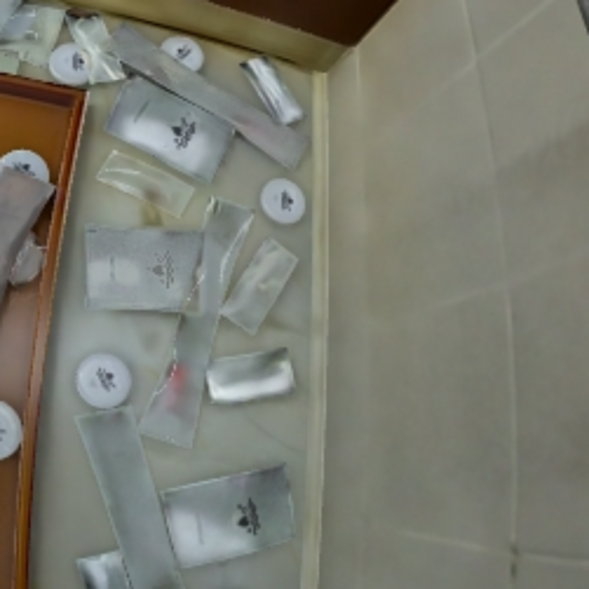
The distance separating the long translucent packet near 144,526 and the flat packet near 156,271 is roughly 0.20 meters.
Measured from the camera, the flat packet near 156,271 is 0.45 meters away.
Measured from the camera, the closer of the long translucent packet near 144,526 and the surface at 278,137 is the long translucent packet near 144,526.
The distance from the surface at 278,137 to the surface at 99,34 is 0.19 meters.
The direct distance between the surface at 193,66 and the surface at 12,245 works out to 0.24 meters.
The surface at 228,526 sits 0.43 meters from the camera.
